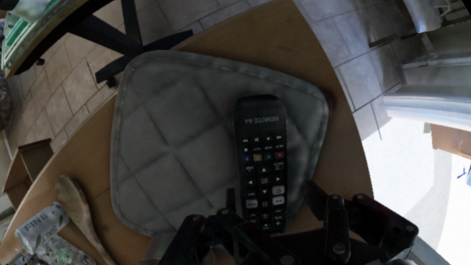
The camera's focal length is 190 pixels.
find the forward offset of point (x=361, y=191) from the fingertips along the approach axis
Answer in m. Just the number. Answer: 0.021
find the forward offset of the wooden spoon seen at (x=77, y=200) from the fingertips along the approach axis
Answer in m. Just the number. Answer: 0.016
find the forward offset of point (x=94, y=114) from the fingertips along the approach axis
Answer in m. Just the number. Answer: 0.023
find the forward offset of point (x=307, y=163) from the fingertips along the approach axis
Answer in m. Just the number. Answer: 0.012
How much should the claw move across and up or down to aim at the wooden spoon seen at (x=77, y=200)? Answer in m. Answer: 0.241 left / 0.034 down
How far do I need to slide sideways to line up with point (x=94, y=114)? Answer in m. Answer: 0.187 left
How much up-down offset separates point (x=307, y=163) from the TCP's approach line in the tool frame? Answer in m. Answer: 0.022 up
